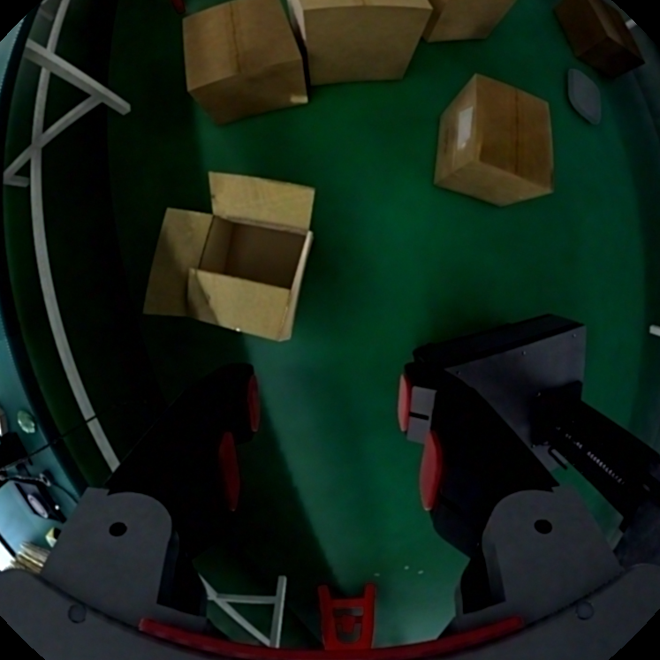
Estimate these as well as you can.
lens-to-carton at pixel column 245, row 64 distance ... 23.5 inches
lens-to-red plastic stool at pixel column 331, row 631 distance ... 44.0 inches
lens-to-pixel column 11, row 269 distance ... 38.4 inches
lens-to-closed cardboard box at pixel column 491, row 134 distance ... 24.1 inches
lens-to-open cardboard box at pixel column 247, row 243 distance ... 38.9 inches
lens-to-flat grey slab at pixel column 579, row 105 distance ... 30.5 inches
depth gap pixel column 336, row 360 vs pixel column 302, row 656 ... 41.8 inches
